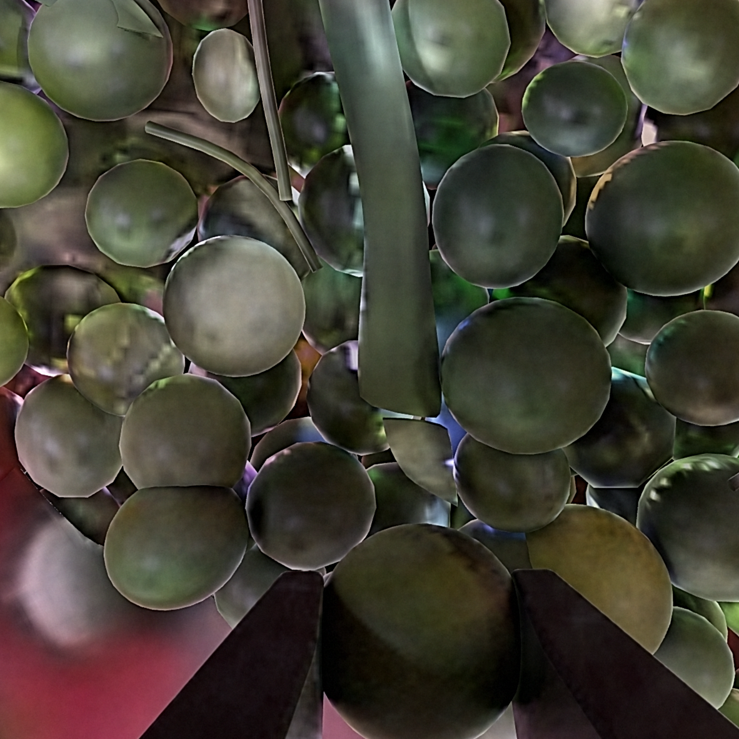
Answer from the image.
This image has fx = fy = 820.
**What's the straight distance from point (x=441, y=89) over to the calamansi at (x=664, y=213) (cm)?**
3.7

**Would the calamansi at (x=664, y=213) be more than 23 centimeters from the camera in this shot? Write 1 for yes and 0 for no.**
0

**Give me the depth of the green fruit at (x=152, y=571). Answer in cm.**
11.3

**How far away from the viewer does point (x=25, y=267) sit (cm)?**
14.3

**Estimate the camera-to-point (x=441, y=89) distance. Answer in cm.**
12.1

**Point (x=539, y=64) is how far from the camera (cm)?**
14.6

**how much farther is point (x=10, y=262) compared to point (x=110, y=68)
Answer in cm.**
2.5

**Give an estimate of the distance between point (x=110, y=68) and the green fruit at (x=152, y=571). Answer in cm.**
7.2

